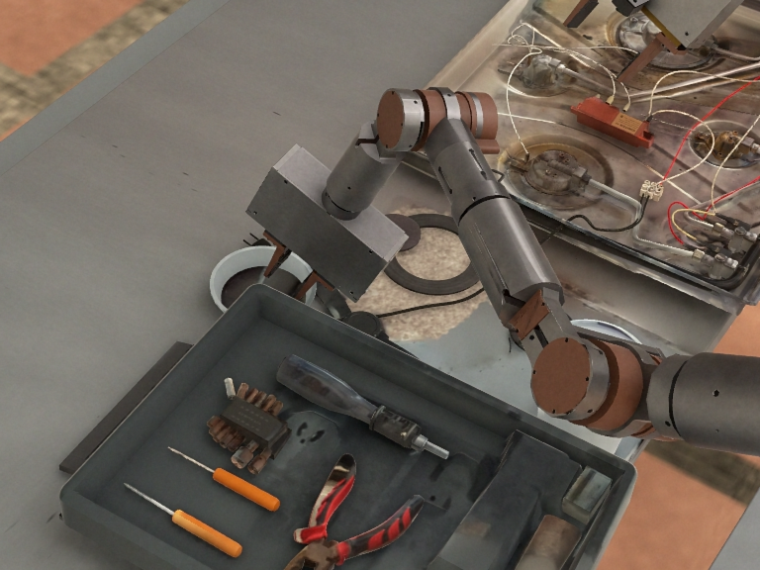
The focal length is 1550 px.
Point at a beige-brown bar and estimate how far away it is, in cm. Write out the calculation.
Location: (554, 546)
Opposite edges: (531, 540), (566, 560)
Size in the image = sqrt((566 - 531)^2 + (560 - 540)^2) = 40 px
True size: about 3.5 cm
Distance = focal length * true size / size in the image = 1550 * 3.5 / 40 = 135.6 cm
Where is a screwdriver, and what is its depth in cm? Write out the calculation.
Location: (312, 384)
Opposite edges: (280, 363), (424, 449)
Size in the image = sqrt((424 - 280)^2 + (449 - 363)^2) = 168 px
True size: about 16.1 cm
Distance = focal length * true size / size in the image = 1550 * 16.1 / 168 = 148.5 cm
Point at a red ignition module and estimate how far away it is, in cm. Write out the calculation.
Location: (611, 122)
Opposite edges: (578, 105), (654, 135)
Size in the image = sqrt((654 - 578)^2 + (135 - 105)^2) = 82 px
True size: about 9.8 cm
Distance = focal length * true size / size in the image = 1550 * 9.8 / 82 = 185.2 cm
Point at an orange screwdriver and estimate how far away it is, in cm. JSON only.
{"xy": [219, 543], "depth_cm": 136.8}
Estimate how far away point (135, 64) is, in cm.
239.5
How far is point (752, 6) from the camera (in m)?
2.025
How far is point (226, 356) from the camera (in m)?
1.530
